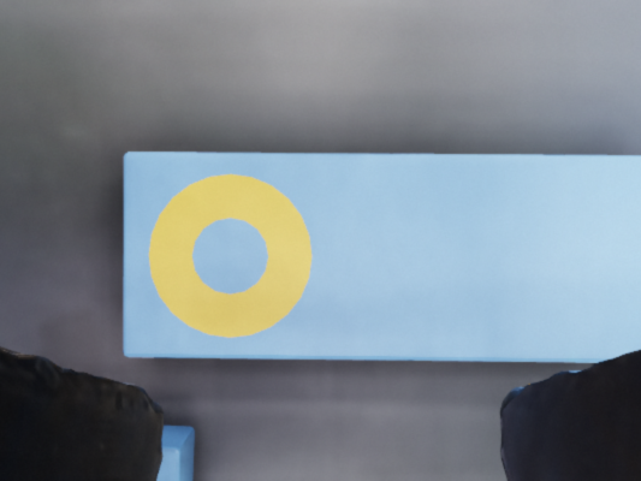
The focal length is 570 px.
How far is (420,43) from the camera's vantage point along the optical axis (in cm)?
13.1

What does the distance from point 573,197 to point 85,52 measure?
11.2 cm

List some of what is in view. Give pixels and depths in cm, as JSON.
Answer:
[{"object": "pale blue box", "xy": [558, 261], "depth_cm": 11.4}]

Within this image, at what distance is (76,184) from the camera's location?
0.434 feet

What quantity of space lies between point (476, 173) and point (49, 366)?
8.4 centimetres

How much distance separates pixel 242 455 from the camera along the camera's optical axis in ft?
0.437

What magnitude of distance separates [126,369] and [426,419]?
0.233 ft

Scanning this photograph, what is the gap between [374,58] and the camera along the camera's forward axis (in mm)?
131

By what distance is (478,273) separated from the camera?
0.375 feet

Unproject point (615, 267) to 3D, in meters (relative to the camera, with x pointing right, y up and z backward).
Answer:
(0.059, -0.005, -0.114)

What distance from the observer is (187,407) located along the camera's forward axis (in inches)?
5.24

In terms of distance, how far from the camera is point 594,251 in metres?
0.114

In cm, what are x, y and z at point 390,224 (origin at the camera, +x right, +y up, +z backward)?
(1.4, 0.3, -11.4)

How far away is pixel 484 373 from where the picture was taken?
0.435 ft

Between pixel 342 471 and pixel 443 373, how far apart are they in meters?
0.033
